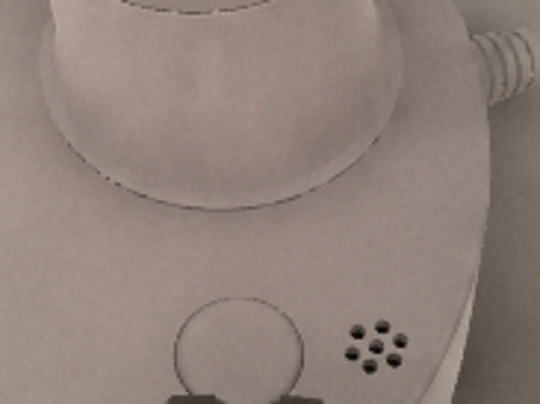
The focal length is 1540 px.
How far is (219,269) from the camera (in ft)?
0.575

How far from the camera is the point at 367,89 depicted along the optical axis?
0.184m

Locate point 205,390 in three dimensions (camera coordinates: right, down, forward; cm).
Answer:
(-0.7, 2.0, 16.6)

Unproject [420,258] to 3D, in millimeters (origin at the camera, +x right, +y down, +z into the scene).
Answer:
(17, 6, 177)

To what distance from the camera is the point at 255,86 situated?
0.551 ft

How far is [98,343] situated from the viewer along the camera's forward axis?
17.0 cm

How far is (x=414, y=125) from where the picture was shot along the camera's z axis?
18.6cm

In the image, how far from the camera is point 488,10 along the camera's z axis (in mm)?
236

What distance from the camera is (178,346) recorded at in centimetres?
16.9

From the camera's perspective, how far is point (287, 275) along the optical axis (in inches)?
6.89

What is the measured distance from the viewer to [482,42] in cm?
21.0
